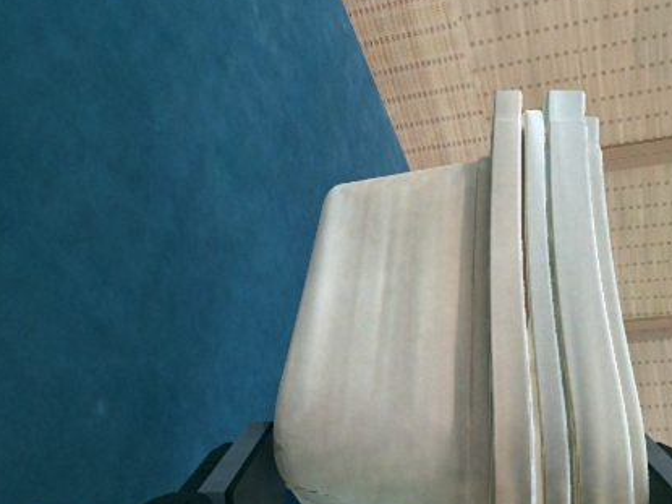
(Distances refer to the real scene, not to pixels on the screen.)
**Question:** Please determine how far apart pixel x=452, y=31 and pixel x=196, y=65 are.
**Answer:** Roughly 96.7 cm.

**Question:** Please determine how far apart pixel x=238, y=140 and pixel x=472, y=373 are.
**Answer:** Roughly 28.5 cm.

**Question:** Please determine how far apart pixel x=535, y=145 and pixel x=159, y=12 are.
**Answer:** Roughly 24.6 cm.

